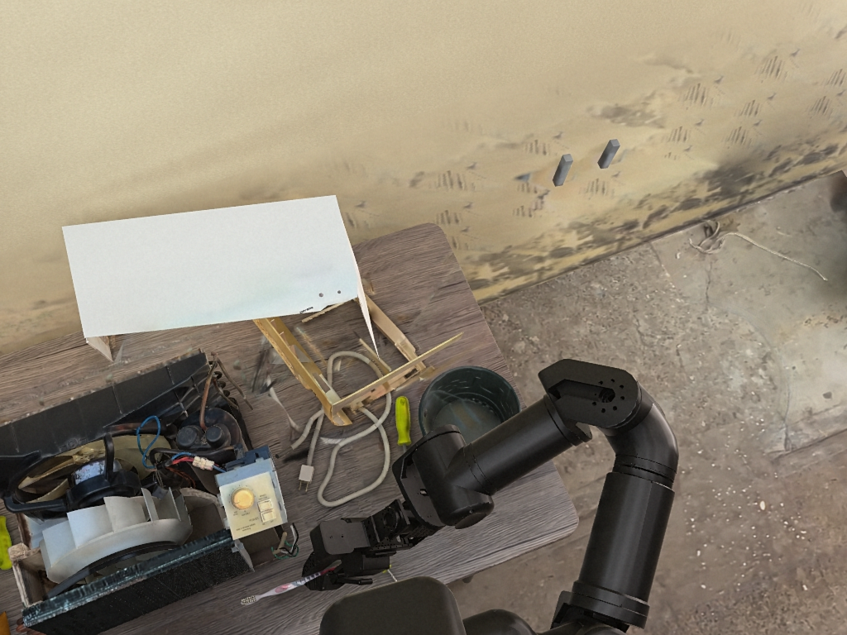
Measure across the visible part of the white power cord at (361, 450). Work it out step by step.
Real size: about 9.5 cm
Endpoints: (339, 442), (389, 460)
Apparent size = sqrt((389 - 339)^2 + (460 - 442)^2) = 53 px
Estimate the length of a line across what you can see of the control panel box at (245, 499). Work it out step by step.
Real size: about 10.9 cm
Endpoints: (233, 461), (256, 532)
Apparent size = sqrt((256 - 233)^2 + (532 - 461)^2) = 75 px
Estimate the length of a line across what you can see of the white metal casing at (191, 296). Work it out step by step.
Real size: about 44.4 cm
Endpoints: (78, 310), (360, 277)
Apparent size = sqrt((360 - 78)^2 + (310 - 277)^2) = 284 px
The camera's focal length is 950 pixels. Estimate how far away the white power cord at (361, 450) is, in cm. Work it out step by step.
Depth = focal length * real size / apparent size = 950 * 9.5 / 53 = 170.3 cm
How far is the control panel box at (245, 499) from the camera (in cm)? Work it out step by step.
Depth = focal length * real size / apparent size = 950 * 10.9 / 75 = 138.1 cm
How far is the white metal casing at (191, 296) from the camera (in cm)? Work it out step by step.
Depth = focal length * real size / apparent size = 950 * 44.4 / 284 = 148.5 cm
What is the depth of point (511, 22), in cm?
164.1
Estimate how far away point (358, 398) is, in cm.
171.1
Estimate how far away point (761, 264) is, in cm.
270.2
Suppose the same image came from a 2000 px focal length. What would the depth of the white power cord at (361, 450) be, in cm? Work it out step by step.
Depth = focal length * real size / apparent size = 2000 * 9.5 / 53 = 358.5 cm
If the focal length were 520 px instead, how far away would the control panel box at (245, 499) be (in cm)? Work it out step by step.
Depth = focal length * real size / apparent size = 520 * 10.9 / 75 = 75.6 cm
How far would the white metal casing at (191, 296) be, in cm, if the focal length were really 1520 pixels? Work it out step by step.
Depth = focal length * real size / apparent size = 1520 * 44.4 / 284 = 237.6 cm
